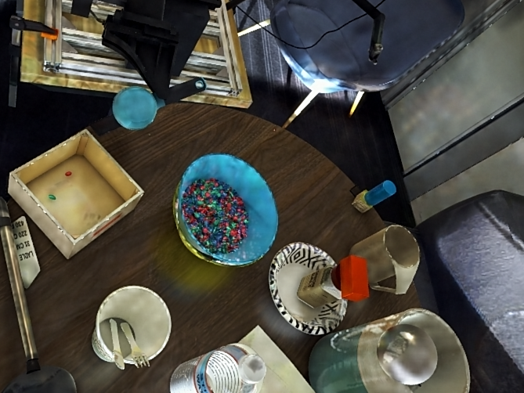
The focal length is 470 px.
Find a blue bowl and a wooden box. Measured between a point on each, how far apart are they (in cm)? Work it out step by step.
Blue bowl: at (255, 196), depth ≈ 77.4 cm
Wooden box: at (110, 196), depth ≈ 73.7 cm
Gap across the image ≈ 23.0 cm
Depth gap = 77.4 − 73.7 = 3.7 cm
Distance = √(gap across the image² + depth gap²) = √(23.0² + 3.7²) = 23.3 cm
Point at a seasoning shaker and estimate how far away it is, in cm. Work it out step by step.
Location: (322, 291)
Opposite edges: (312, 272), (324, 305)
Apparent size = √((324 − 312)² + (305 − 272)²) = 35 px
Physical size ≈ 5.5 cm
Distance from the camera = focal length × physical size / apparent size = 470 × 5.5 / 35 = 73.9 cm
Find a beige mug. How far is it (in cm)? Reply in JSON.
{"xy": [389, 249], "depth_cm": 88.1}
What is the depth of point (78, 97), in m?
2.025
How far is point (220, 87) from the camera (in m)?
1.264
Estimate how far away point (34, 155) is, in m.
1.815
